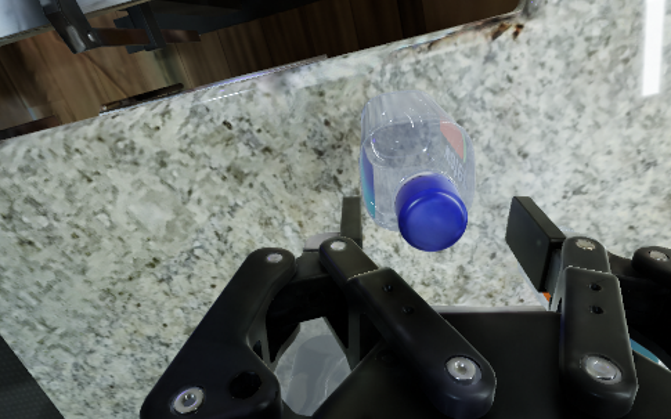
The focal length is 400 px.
- What's the distance to the spot at pixel (478,414) from the camera position?
- Depth: 68 mm.
- From the camera's point of view, how much farther is the spot at pixel (359,3) than the spot at pixel (507,408)?
- The spot at pixel (359,3) is 1042 mm farther back.
- Along the camera's optical axis, how much farther is the spot at pixel (101,400) than the spot at pixel (318,140)?
- It's 145 mm farther away.
- Compute the depth of the spot at pixel (321,13) in camera coordinates.
- The depth is 1132 mm.
